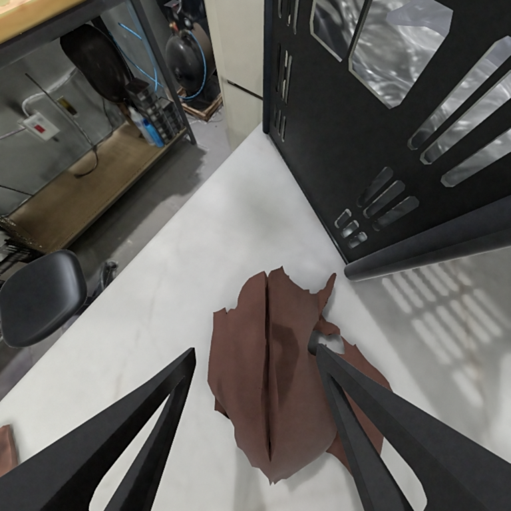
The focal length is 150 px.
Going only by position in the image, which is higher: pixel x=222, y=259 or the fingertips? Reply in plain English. Pixel x=222, y=259 is higher in the image.
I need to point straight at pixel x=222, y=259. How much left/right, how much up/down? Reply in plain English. Shift 4 centimeters to the left and 4 centimeters up.
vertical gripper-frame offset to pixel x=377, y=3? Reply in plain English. Approximately 30 centimeters up.
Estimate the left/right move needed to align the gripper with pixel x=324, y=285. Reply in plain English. 8 centimeters to the right, approximately.
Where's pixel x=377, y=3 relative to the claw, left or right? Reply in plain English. Easy: right.
